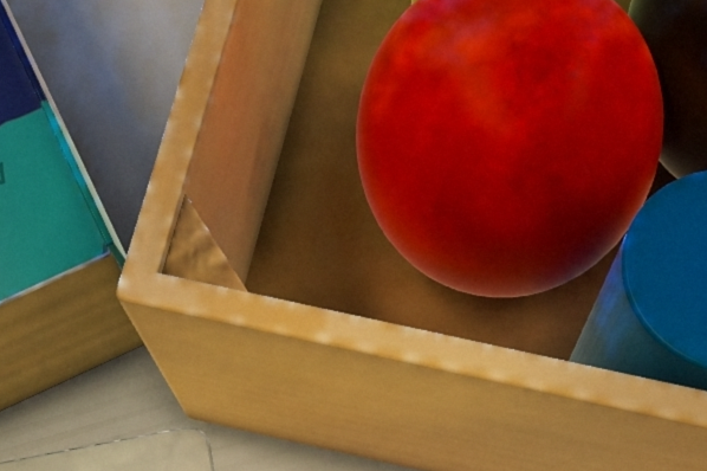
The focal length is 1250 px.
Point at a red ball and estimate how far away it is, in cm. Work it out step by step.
Pixel: (495, 103)
Edges: (355, 129), (662, 129)
Size in the image = 662 - 355 = 307 px
Actual size ~ 4.7 cm
Depth = focal length * actual size / size in the image = 1250 * 4.7 / 307 = 19.1 cm
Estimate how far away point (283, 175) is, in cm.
23.9
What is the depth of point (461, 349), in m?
0.17
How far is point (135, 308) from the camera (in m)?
0.17
